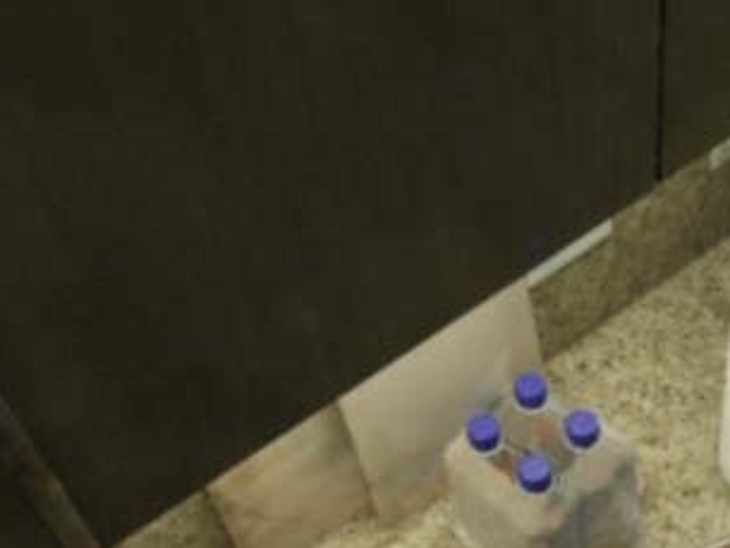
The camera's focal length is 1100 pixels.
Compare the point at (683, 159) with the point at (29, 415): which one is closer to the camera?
the point at (29, 415)

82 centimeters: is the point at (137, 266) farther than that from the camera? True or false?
false

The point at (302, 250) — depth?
51.5 centimeters

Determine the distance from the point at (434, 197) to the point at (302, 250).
7.7 centimeters

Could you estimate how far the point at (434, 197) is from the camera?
55.0 centimeters

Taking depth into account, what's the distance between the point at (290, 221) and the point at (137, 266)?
7.7 centimeters

